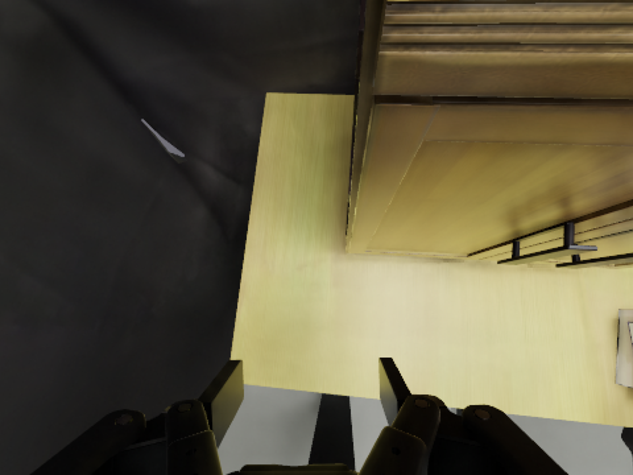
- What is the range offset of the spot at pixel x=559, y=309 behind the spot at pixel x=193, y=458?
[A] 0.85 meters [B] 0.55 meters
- B
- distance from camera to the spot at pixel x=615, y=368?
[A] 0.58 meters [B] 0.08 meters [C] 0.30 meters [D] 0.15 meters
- A
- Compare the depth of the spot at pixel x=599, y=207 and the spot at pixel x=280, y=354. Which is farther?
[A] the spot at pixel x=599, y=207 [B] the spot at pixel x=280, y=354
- B
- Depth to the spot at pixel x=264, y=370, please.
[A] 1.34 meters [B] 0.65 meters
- B
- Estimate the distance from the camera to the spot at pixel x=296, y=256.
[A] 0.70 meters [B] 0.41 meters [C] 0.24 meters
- A
